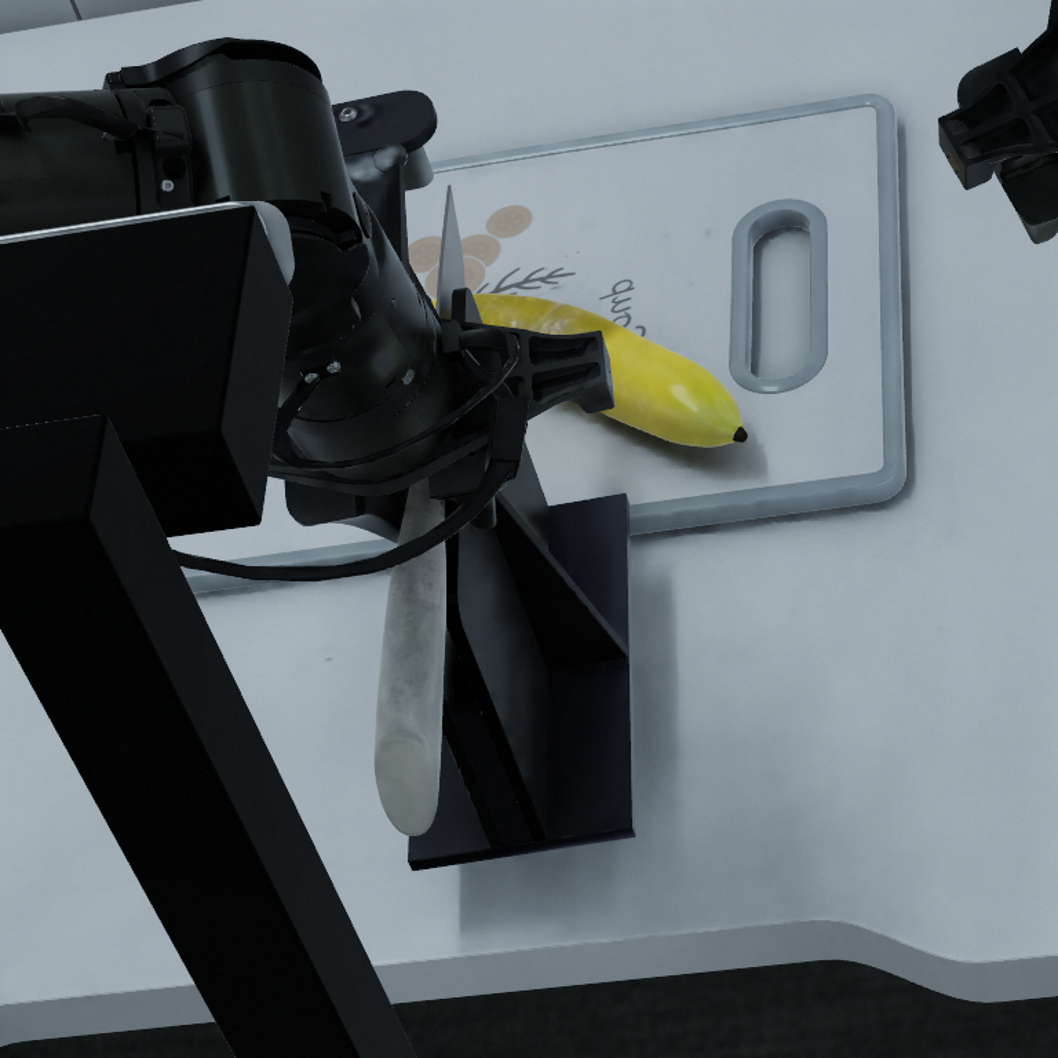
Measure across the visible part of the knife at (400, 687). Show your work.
True size ~ 2.0 cm
Endpoints: (377, 687), (443, 689)
Size in pixels = sqrt((443 - 377)**2 + (689 - 687)**2) = 66 px
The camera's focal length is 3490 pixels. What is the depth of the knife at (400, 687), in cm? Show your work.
Distance from the camera = focal length * true size / size in pixels = 3490 * 2.0 / 66 = 105.8 cm
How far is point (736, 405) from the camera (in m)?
1.313
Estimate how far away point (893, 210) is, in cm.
140.0
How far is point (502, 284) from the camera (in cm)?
142.9
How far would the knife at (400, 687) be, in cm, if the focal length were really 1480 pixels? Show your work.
Distance from the camera = focal length * true size / size in pixels = 1480 * 2.0 / 66 = 44.8 cm
